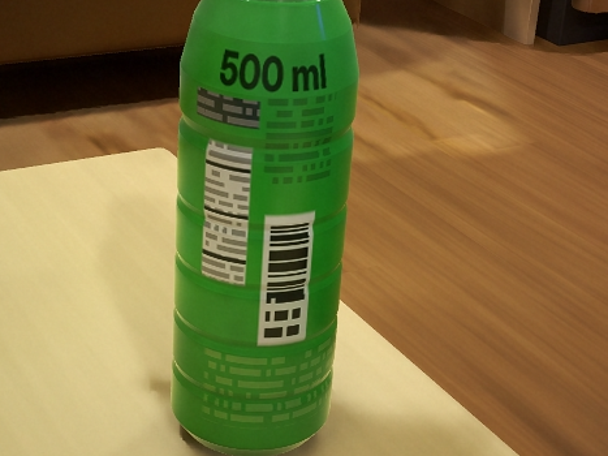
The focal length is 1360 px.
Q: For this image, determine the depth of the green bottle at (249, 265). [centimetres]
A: Depth: 47.1 centimetres.
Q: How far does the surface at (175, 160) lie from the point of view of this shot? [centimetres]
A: 76.2 centimetres from the camera.
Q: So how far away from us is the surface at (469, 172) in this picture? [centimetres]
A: Estimated at 190.8 centimetres.
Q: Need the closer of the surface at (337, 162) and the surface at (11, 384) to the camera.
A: The surface at (337, 162) is nearer.
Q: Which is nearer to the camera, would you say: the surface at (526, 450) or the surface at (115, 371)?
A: The surface at (115, 371) is closer to the camera.
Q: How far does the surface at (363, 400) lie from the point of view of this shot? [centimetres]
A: 55.5 centimetres or so.
